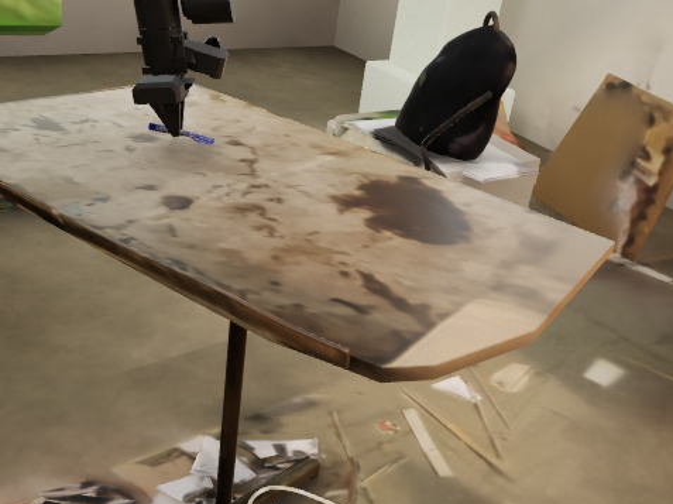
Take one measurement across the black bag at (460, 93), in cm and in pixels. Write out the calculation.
True size ≈ 46.2 cm
Opposite edges: (424, 166), (497, 19)
Apparent size = √((497 − 424)² + (166 − 19)²) = 164 px
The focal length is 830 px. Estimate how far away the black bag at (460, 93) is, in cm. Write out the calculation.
Depth = focal length × true size / apparent size = 830 × 46.2 / 164 = 233.8 cm
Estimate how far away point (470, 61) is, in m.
2.378
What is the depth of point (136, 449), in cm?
166.5
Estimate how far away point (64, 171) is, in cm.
107.3
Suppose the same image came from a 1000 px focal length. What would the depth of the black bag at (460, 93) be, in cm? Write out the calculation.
Depth = focal length × true size / apparent size = 1000 × 46.2 / 164 = 281.7 cm
